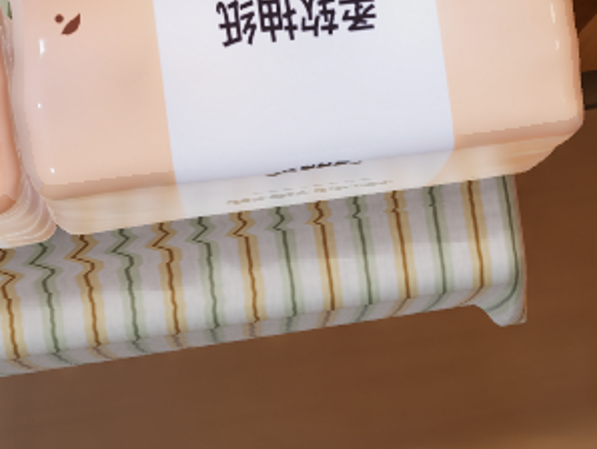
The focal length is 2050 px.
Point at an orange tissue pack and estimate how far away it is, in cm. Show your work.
Location: (489, 57)
Endpoints: (12, 107), (574, 29)
Size in pixels = √((574 - 12)² + (107 - 29)²) = 567 px
Actual size ≈ 11.1 cm
Depth = focal length × actual size / size in pixels = 2050 × 11.1 / 567 = 40.1 cm
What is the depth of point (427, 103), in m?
0.405
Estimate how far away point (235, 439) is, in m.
0.772
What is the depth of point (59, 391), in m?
0.767
